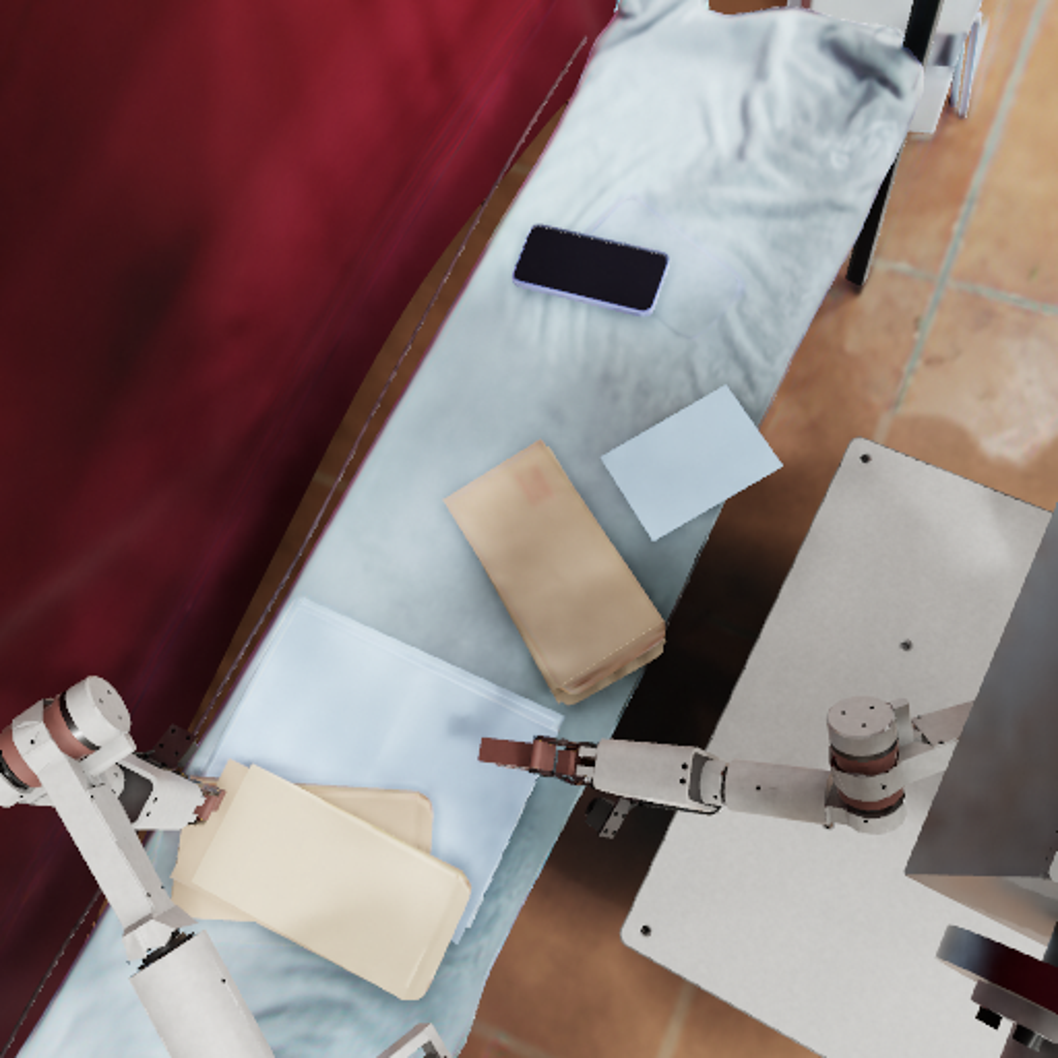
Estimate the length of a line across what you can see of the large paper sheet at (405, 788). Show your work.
Actual size ≈ 29.6 cm
Opposite edges: (242, 710), (507, 838)
Size in pixels = sqrt((507 - 242)^2 + (838 - 710)^2) = 294 px
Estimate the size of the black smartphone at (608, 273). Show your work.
Actual size ≈ 16.1 cm
Opposite edges: (520, 252), (660, 286)
Size in pixels = sqrt((660 - 520)^2 + (286 - 252)^2) = 144 px
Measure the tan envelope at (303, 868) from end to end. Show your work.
Actual size ≈ 24.4 cm
Opposite edges: (221, 826), (448, 943)
Size in pixels = sqrt((448 - 221)^2 + (943 - 826)^2) = 255 px
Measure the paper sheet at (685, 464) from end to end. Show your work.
Actual size ≈ 15.0 cm
Opposite edges: (626, 499), (754, 425)
Size in pixels = sqrt((754 - 626)^2 + (499 - 425)^2) = 148 px
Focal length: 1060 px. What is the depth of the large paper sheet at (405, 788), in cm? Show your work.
Depth = focal length * actual size / size in pixels = 1060 * 29.6 / 294 = 106.7 cm
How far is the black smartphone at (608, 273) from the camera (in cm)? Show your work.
Depth = focal length * actual size / size in pixels = 1060 * 16.1 / 144 = 118.5 cm
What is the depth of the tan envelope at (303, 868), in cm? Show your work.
Depth = focal length * actual size / size in pixels = 1060 * 24.4 / 255 = 101.4 cm
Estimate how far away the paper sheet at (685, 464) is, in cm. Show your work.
Depth = focal length * actual size / size in pixels = 1060 * 15.0 / 148 = 107.4 cm
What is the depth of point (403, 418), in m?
1.137
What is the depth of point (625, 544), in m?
1.057
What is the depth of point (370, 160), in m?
1.456
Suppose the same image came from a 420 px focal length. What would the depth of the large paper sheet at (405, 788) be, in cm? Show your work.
Depth = focal length * actual size / size in pixels = 420 * 29.6 / 294 = 42.3 cm
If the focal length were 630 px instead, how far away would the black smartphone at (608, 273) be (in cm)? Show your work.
Depth = focal length * actual size / size in pixels = 630 * 16.1 / 144 = 70.4 cm
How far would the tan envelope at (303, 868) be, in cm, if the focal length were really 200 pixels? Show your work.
Depth = focal length * actual size / size in pixels = 200 * 24.4 / 255 = 19.1 cm
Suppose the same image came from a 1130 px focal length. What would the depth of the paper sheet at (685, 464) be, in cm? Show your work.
Depth = focal length * actual size / size in pixels = 1130 * 15.0 / 148 = 114.5 cm
